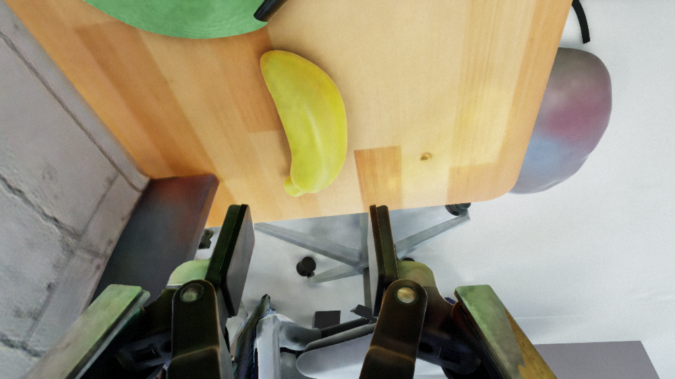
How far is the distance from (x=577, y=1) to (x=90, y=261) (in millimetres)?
883

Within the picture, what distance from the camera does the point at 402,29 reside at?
0.179 metres

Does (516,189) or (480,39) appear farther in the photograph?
(516,189)

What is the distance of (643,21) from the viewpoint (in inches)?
30.33

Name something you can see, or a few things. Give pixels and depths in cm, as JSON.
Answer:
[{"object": "yellow banana", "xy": [322, 158], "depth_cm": 19.6}]

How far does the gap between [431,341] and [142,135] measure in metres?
0.200

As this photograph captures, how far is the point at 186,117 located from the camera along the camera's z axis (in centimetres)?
21.8

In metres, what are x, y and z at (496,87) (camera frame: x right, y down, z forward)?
(0.084, -0.054, 0.204)

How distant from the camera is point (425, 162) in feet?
0.813

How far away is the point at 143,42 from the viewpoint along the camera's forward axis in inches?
7.22

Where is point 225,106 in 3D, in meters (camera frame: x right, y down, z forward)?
(-0.062, -0.046, 0.212)

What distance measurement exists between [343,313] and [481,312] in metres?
1.892

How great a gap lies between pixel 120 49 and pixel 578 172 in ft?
4.020

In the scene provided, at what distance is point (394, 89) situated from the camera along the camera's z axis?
20.5 cm

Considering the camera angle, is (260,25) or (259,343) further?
(259,343)

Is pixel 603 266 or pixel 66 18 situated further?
pixel 603 266

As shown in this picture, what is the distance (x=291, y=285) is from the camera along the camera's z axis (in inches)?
65.40

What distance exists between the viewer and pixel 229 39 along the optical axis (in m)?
0.183
